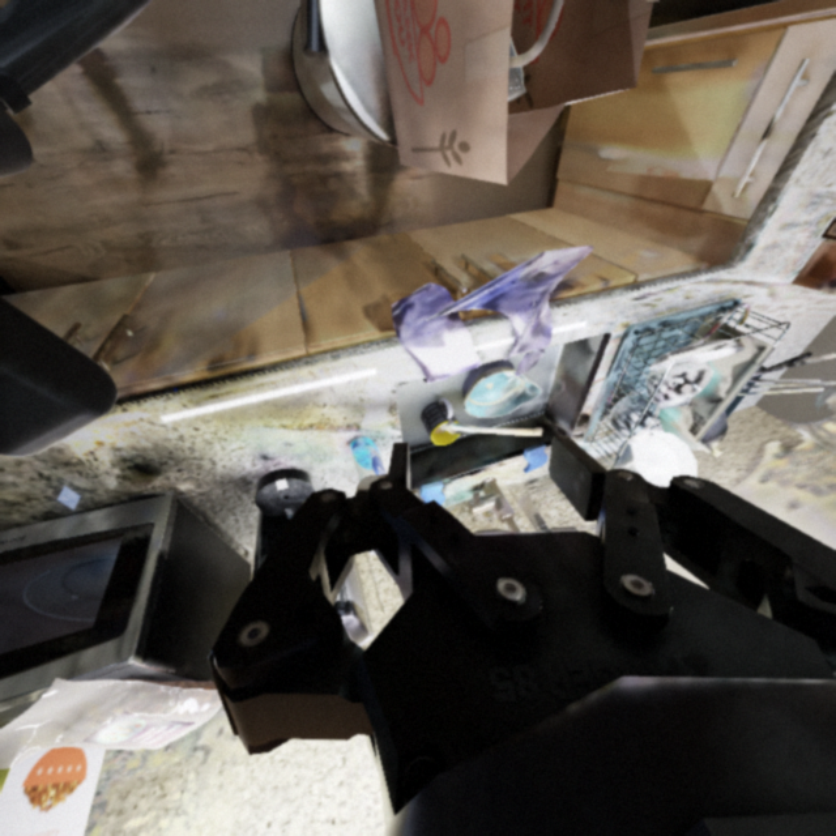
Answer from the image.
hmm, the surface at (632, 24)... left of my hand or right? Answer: Right
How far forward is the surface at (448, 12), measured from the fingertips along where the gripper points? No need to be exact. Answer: 27 cm
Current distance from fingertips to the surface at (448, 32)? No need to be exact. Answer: 43 cm
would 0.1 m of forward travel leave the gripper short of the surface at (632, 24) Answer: Yes
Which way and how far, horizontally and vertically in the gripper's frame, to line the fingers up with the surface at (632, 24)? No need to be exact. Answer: 18 cm right; 31 cm up
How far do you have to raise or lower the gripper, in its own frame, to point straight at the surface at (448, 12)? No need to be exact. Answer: 33 cm up
